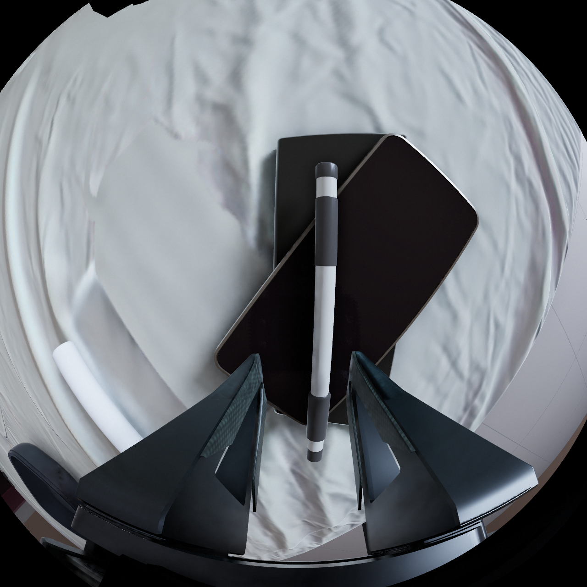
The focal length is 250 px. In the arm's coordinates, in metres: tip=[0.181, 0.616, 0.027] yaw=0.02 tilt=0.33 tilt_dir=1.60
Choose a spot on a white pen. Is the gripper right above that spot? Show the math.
White pen: at (326, 222)
Spot straight below the gripper: (303, 347)
Gap right in the picture ≈ 0.012 m
Gap up in the picture ≈ 0.059 m
Picture right, in the arm's axes = (cos(yaw), sin(yaw)) = (cos(0.02), sin(0.02)) = (1.000, 0.020)
Picture up, in the arm's axes = (-sin(yaw), cos(yaw)) = (-0.020, 1.000)
Move = gap right × picture right + gap up × picture up = 0.012 × (1.000, 0.020) + 0.059 × (-0.020, 1.000) = (0.011, 0.059) m
Target = tip + move = (0.181, 0.616) + (0.011, 0.059) = (0.192, 0.675) m
Distance to move = √(0.011² + 0.059²) = 0.060 m
Lined up (within 0.02 m)? 0.060 ≥ 0.02, so no
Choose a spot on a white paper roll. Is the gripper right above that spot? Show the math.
White paper roll: at (107, 409)
Spot straight below the gripper: (303, 347)
Gap right in the picture ≈ -0.156 m
Gap up in the picture ≈ -0.063 m
Picture right, in the arm's axes = (cos(yaw), sin(yaw)) = (cos(0.02), sin(0.02)) = (1.000, 0.020)
Picture up, in the arm's axes = (-sin(yaw), cos(yaw)) = (-0.020, 1.000)
Move = gap right × picture right + gap up × picture up = -0.156 × (1.000, 0.020) + (-0.063) × (-0.020, 1.000) = (-0.155, -0.066) m
Target = tip + move = (0.181, 0.616) + (-0.155, -0.066) = (0.026, 0.550) m
Distance to move = √((-0.155)² + (-0.066)²) = 0.168 m
Lined up (within 0.02 m)? 0.168 ≥ 0.02, so no
